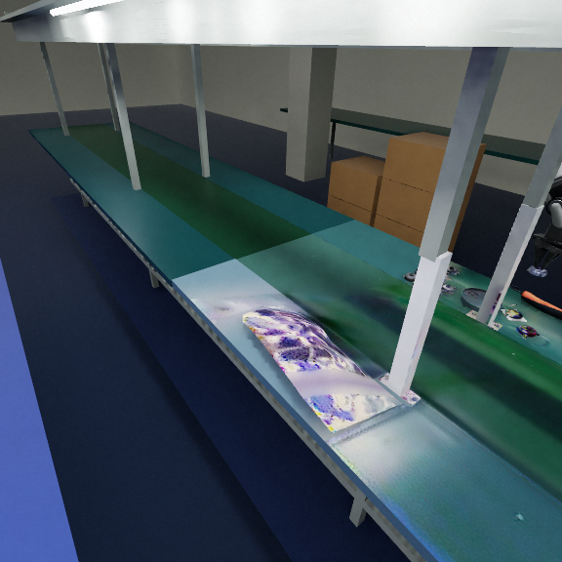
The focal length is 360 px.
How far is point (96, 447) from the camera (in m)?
1.636
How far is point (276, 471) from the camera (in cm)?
155.7
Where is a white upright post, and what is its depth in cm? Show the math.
Pixel: (509, 257)
Edge pixels: (482, 323), (541, 205)
Size in the image = sqrt((541 - 482)**2 + (323 - 205)**2) = 132 px
True size ~ 42.0 cm
Distance = focal length * true size / size in the image = 360 * 42.0 / 132 = 114.5 cm
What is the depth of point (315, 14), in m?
0.666
